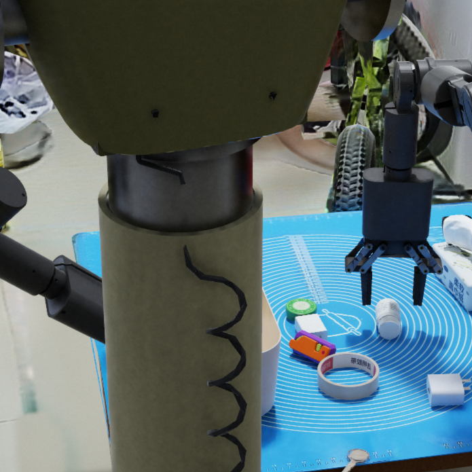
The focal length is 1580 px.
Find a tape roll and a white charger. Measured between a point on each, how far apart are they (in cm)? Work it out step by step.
Tape roll: pixel (339, 388), depth: about 214.0 cm
White charger: pixel (445, 392), depth: about 213.7 cm
Difference in the image plane: about 14.3 cm
Depth difference = 214.0 - 213.7 = 0.3 cm
Straight-line distance = sqrt(difference in the image plane^2 + depth difference^2) = sqrt(14.3^2 + 0.3^2) = 14.3 cm
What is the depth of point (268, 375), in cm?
206.1
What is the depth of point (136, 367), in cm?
153.4
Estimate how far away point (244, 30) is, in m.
1.356
